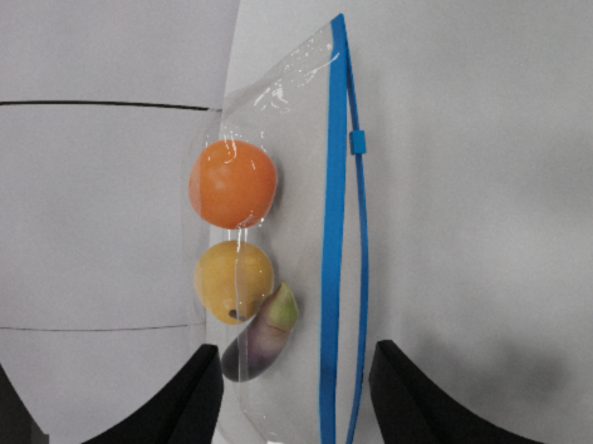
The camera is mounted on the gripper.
Q: Break down the path from the hand to the clear zip bag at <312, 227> into its three gripper-frame parts. (Unit: centimeters) Reply in plain English.
A: Shift 0.7 centimetres right, 3.4 centimetres up and 4.9 centimetres forward.
Q: Break down the path from the hand to the point at <137, 147> into its three gripper-frame parts. (Unit: centimeters) Reply in plain English.
A: Shift 21.8 centimetres left, 5.3 centimetres up and 32.2 centimetres forward.
Q: Break down the path from the hand to the point at <349, 0> into its three gripper-frame parts. (Unit: centimeters) Reply in plain English.
A: Shift 4.0 centimetres right, 17.0 centimetres up and 13.2 centimetres forward.
Q: How far do the fingertips need to slide left or right to match up with the point at <123, 267>, in centimeters? Reply in plain English.
A: 27.3 centimetres left, approximately.
Q: If the gripper moves 20 centimetres in the direction it points, is it still short of the point at <123, 267>, or not?
A: yes
